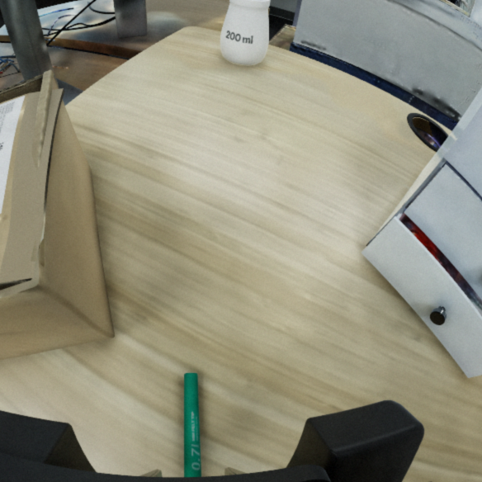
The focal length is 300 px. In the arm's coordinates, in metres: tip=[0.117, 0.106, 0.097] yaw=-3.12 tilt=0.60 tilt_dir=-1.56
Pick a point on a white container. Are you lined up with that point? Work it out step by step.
White container: pixel (246, 38)
Where the gripper would land, going straight down: (192, 464)
Error right in the picture ≈ 0.078 m
Error up in the picture ≈ 0.434 m
Picture right, in the arm's axes = (cos(yaw), sin(yaw)) = (cos(-3.12), sin(-3.12)) = (-1.000, -0.022)
Picture up, in the arm's axes = (-sin(yaw), cos(yaw)) = (0.022, -1.000)
Move = error right · picture right + error up · picture up = 0.078 · (-1.000, -0.022) + 0.434 · (0.022, -1.000) = (-0.068, -0.436) m
Goal = tip + move = (0.117, 0.106) + (-0.068, -0.436) = (0.049, -0.330) m
Length of the move = √((-0.068)² + (-0.436)²) = 0.441 m
Lined up (within 0.02 m)? 0.441 ≥ 0.02, so no
